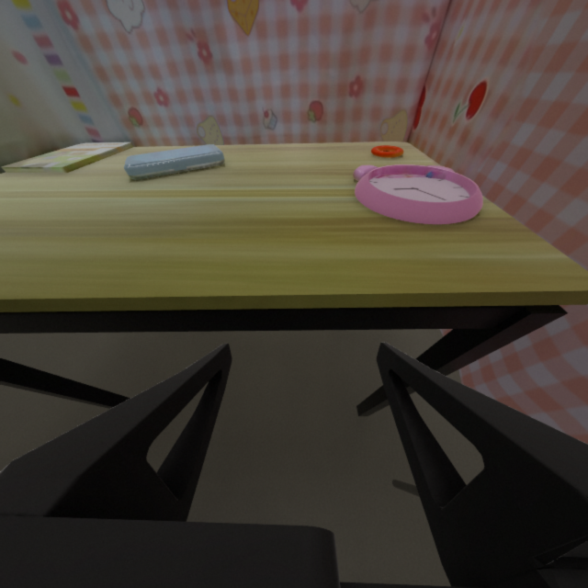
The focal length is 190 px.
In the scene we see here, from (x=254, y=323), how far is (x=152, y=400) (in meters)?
0.154

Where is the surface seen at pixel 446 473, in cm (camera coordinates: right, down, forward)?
(6.0, 7.1, 7.3)

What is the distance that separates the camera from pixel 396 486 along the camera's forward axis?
0.586 meters

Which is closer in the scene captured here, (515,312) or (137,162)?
(515,312)

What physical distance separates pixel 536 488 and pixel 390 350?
58mm

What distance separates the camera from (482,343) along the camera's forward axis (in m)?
0.233

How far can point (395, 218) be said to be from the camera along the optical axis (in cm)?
26.2

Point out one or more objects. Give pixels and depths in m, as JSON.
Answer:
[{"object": "picture book", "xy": [70, 156], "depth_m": 0.491}, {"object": "pale blue pencil case", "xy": [167, 162], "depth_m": 0.393}]

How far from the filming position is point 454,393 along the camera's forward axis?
2.37 inches

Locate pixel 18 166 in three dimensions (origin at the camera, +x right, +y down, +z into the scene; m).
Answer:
(-0.657, -0.304, 0.443)

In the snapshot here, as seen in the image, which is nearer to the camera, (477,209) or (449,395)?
(449,395)

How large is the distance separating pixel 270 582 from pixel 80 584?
0.029 meters

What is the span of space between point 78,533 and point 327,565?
0.042 metres

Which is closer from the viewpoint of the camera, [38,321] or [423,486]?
[423,486]

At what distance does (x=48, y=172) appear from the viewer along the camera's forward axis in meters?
0.444

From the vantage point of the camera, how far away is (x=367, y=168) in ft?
1.125

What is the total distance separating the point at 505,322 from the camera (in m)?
0.205

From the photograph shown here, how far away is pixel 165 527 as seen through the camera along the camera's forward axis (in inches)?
1.25
